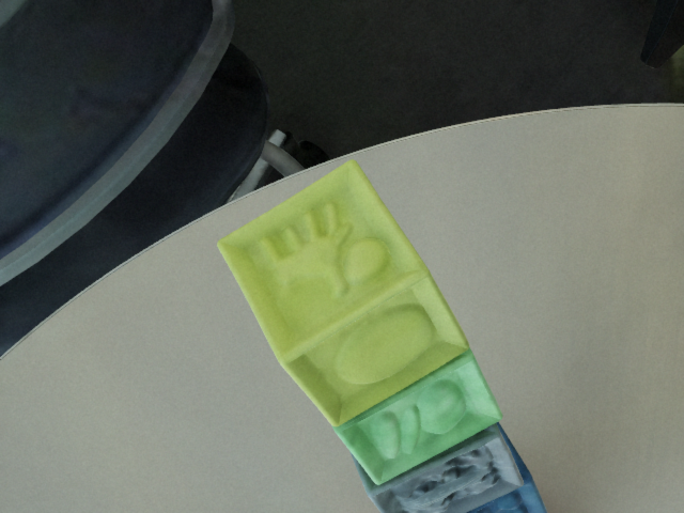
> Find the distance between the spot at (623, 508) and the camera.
Around 24.6 inches.
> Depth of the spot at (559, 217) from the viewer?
Close to 28.0 inches.
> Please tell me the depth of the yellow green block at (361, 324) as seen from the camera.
I'd say 16.2 inches.
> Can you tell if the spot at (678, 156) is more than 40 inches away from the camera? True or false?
False
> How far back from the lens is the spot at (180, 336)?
Roughly 29.3 inches.
